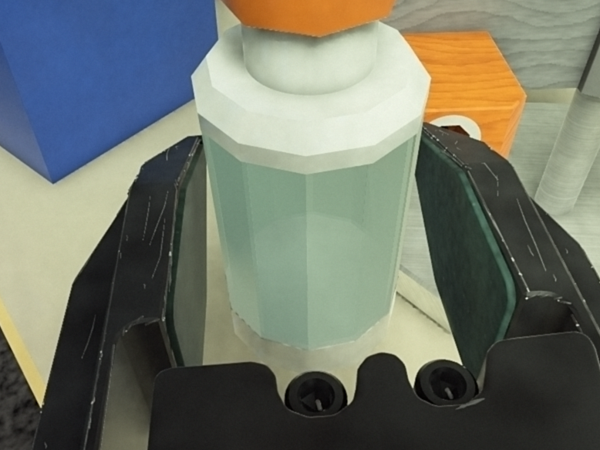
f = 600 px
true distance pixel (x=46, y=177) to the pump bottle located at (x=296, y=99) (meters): 0.239
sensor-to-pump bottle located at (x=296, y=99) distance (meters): 0.092
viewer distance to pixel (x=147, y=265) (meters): 0.080
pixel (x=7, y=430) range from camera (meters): 1.018
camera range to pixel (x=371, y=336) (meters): 0.137
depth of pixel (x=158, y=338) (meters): 0.076
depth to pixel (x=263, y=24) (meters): 0.083
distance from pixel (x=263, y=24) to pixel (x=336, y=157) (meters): 0.022
